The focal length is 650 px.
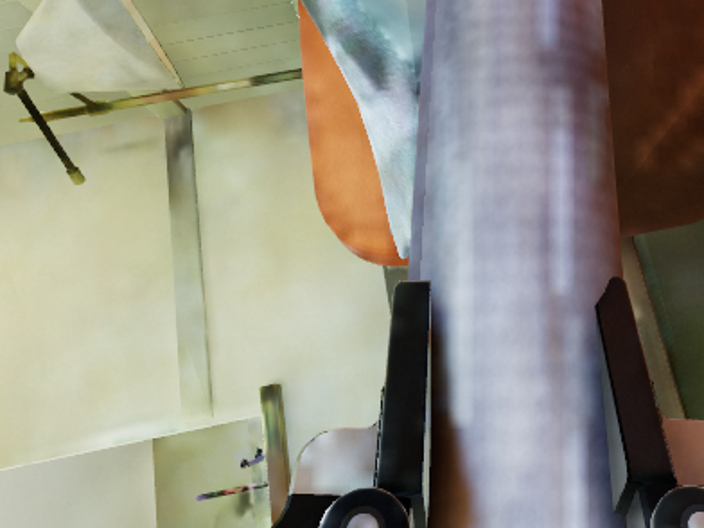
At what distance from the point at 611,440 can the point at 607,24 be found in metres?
0.27

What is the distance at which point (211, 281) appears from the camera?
69.81 inches

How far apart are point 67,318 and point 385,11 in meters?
1.66

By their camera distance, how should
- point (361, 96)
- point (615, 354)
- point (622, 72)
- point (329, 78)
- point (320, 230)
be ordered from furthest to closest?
point (320, 230), point (329, 78), point (361, 96), point (622, 72), point (615, 354)

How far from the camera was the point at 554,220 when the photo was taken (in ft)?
0.36

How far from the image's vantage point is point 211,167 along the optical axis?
1.84m

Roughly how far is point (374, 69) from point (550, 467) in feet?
1.09

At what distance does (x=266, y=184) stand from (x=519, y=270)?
67.90 inches

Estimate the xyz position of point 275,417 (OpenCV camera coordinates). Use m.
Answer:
(-0.166, 0.348, 1.634)

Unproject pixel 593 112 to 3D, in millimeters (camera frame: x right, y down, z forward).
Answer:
(48, -30, 120)

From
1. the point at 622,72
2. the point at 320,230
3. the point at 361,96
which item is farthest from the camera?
the point at 320,230

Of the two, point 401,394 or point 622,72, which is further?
point 622,72

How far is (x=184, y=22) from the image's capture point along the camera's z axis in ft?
4.75

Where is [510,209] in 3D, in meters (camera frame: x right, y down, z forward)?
(0.029, -0.010, 0.114)

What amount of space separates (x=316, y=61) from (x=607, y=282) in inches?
21.09

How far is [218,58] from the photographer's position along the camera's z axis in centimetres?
162.0

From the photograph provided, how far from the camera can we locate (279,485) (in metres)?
1.60

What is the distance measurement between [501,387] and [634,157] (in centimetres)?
28.3

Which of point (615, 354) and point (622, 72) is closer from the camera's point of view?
point (615, 354)

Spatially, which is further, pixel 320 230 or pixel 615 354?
pixel 320 230

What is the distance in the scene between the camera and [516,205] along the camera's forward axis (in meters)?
0.11

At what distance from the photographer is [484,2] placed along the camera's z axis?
0.13 metres

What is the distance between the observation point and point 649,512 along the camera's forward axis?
0.09 meters
